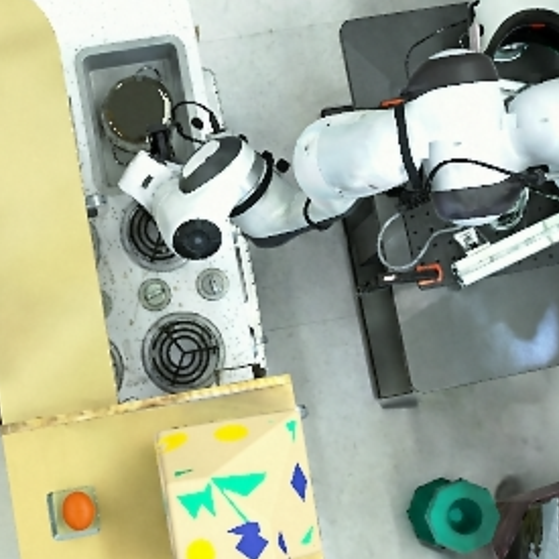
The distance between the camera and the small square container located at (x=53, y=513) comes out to 1.92 m.
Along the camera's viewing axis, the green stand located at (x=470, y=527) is 2.84 m out.
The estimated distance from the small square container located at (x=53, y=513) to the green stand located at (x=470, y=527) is 1.13 m.
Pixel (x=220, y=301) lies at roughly 2.44 m from the camera.
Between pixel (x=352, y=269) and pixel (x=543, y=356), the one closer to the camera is pixel (x=543, y=356).
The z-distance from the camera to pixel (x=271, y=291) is 3.02 m.
